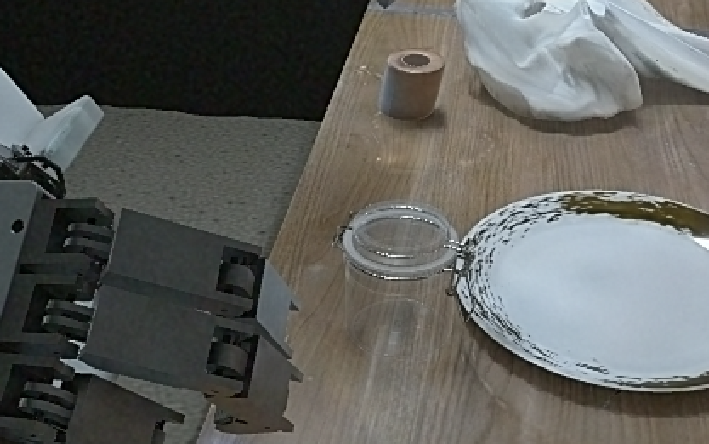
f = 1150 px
distance camera to the tape roll at (403, 84) = 109.3 cm
estimated 3D distance, the white plate at (624, 310) to the white cloth at (551, 79) = 32.6 cm
nearer item, the spot at pixel (301, 256) vs the clear jar at (383, 279) = the clear jar at (383, 279)
farther one between the white plate at (624, 310) and the white cloth at (551, 79) = the white cloth
the tape roll at (403, 84)–the clear jar at (383, 279) distance = 36.1 cm
